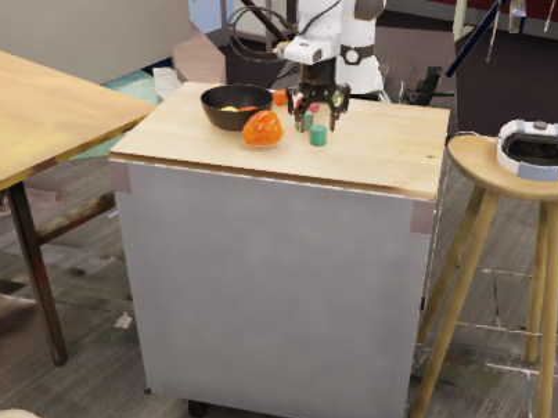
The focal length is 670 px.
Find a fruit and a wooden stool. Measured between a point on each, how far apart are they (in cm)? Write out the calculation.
Fruit: at (272, 133), depth ≈ 144.3 cm
Wooden stool: at (464, 152), depth ≈ 171.9 cm
Offset across the image ≈ 47.5 cm
Depth offset = 171.9 - 144.3 = 27.6 cm
Straight-line distance = √(offset across the image² + depth offset²) = √(47.5² + 27.6²) = 54.9 cm
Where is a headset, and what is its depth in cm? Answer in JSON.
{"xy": [529, 143], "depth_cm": 168.4}
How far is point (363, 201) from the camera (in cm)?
138.2
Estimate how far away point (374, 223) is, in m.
1.406
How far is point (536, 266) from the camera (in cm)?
202.0
